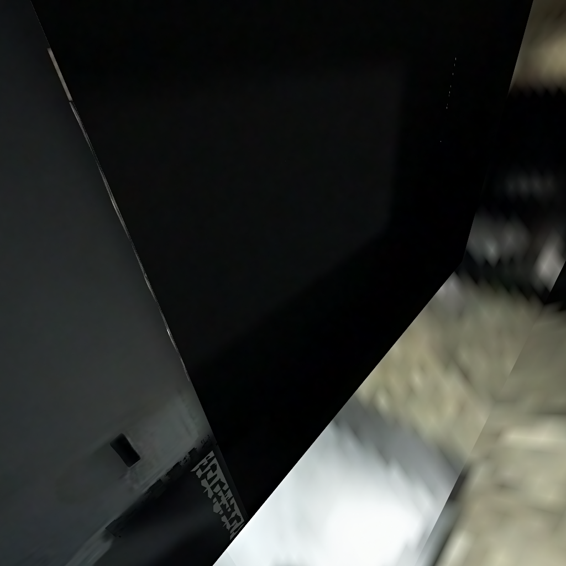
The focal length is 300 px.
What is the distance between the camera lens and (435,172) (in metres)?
2.405

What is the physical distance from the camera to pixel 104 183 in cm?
75.7

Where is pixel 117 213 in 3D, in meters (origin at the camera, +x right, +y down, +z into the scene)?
(-0.445, -0.187, 0.802)

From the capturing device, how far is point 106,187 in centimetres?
76.3

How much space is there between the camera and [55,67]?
24.57 inches

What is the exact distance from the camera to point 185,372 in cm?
116.4

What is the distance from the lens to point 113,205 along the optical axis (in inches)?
31.05

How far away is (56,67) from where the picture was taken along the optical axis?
24.59 inches

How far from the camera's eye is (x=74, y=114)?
2.202ft

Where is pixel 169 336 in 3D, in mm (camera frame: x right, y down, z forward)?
(-400, 189, 1056)

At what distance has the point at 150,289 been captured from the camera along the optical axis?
943 millimetres
